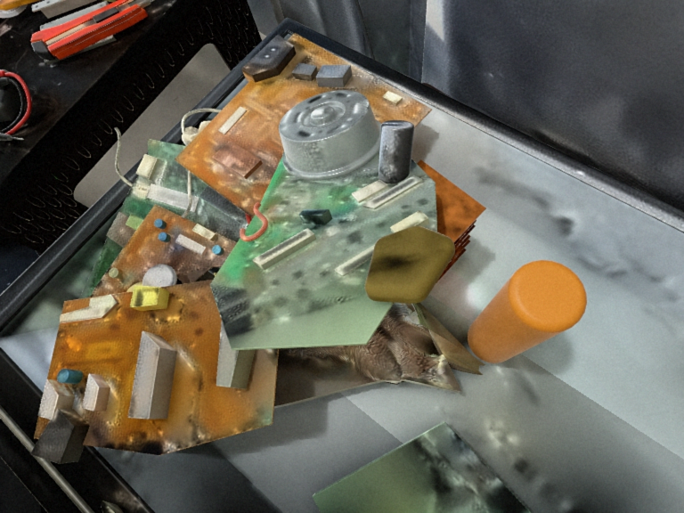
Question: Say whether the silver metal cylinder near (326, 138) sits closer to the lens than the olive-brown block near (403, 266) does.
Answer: No.

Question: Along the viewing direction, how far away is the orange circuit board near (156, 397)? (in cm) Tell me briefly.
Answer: Roughly 28.3cm.

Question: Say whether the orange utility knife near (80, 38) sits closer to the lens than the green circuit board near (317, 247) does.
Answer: No.

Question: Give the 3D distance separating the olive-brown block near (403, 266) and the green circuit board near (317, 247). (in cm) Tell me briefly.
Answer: Roughly 6.5cm in a straight line.

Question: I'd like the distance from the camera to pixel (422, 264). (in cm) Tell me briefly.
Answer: Estimated at 23.2cm.

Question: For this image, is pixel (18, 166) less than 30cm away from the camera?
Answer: No.

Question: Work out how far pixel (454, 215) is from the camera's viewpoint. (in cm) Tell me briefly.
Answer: 30.8cm from the camera.

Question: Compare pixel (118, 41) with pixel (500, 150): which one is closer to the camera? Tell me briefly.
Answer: Pixel (500, 150) is the nearer one.

